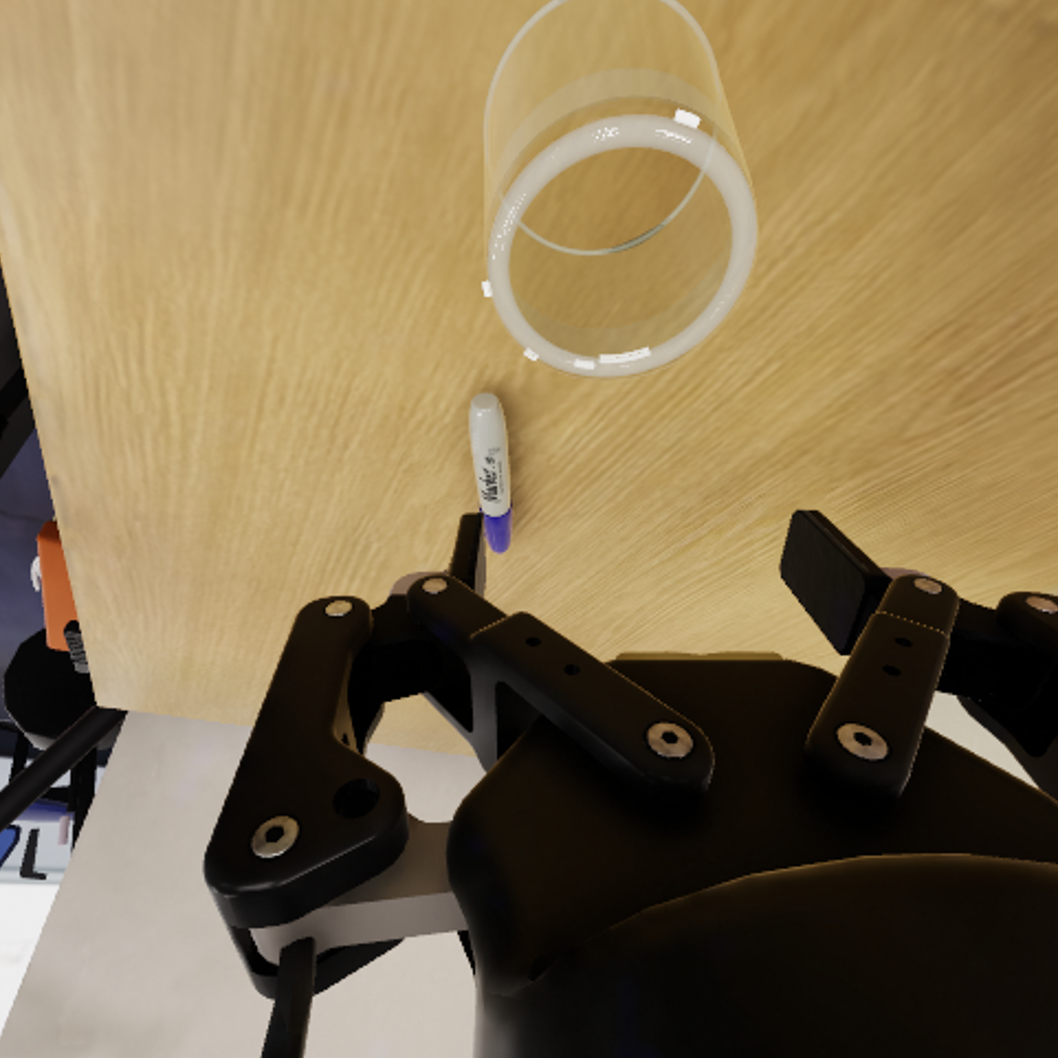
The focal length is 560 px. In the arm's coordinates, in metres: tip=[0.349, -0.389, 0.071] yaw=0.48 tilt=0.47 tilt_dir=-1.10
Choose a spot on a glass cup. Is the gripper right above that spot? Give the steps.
Glass cup: at (665, 251)
Where the gripper would land: (596, 279)
Offset right in the image ≈ 0.005 m
Offset up in the image ≈ 0.061 m
Image right, in the arm's axes = (cos(yaw), sin(yaw)) = (cos(0.48), sin(0.48)) = (0.887, 0.462)
Image up, in the arm's axes = (-sin(yaw), cos(yaw)) = (-0.462, 0.887)
Move = offset right × image right + offset up × image up = 0.005 × (0.887, 0.462) + 0.061 × (-0.462, 0.887) = (-0.024, 0.056) m
Target = tip + move = (0.349, -0.389) + (-0.024, 0.056) = (0.325, -0.333) m
Distance to move = √((-0.024)² + 0.056²) = 0.061 m
Lined up (within 0.02 m)? 0.061 ≥ 0.02, so no
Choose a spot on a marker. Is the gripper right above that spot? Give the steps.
Marker: at (496, 522)
Where the gripper would land: (596, 279)
Offset right in the image ≈ -0.048 m
Offset up in the image ≈ -0.147 m
Image right, in the arm's axes = (cos(yaw), sin(yaw)) = (cos(0.48), sin(0.48)) = (0.887, 0.462)
Image up, in the arm's axes = (-sin(yaw), cos(yaw)) = (-0.462, 0.887)
Move = offset right × image right + offset up × image up = -0.048 × (0.887, 0.462) + (-0.147) × (-0.462, 0.887) = (0.025, -0.153) m
Target = tip + move = (0.349, -0.389) + (0.025, -0.153) = (0.374, -0.542) m
Distance to move = √(0.025² + (-0.153)²) = 0.155 m
Lined up (within 0.02 m)? 0.155 ≥ 0.02, so no
